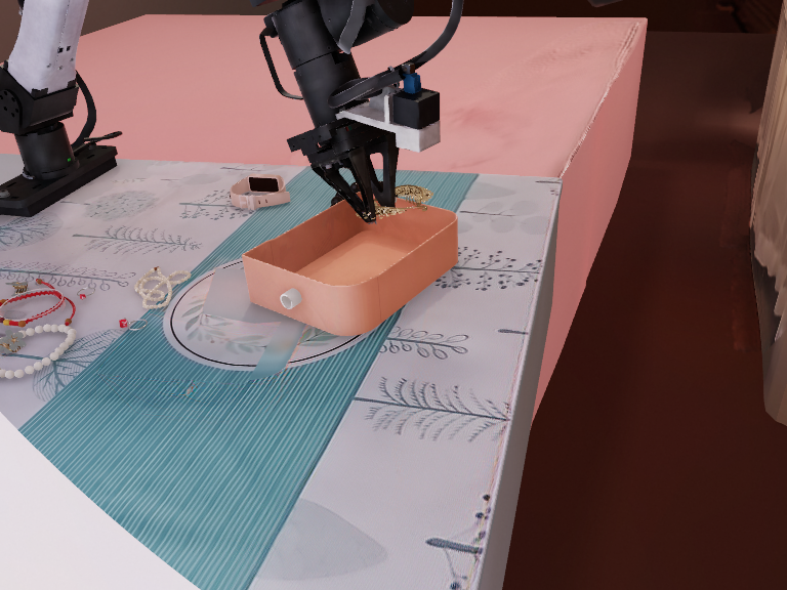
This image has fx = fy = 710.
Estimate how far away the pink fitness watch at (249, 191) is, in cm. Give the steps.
Actual size ≈ 7.0 cm
Edges: (229, 196), (284, 184)
Size in the image = √((284 - 229)² + (196 - 184)²) = 56 px
Depth = focal length · actual size / size in the image = 710 · 7.0 / 56 = 88.8 cm
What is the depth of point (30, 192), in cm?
90.3
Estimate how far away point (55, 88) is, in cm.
87.4
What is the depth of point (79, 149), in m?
1.000
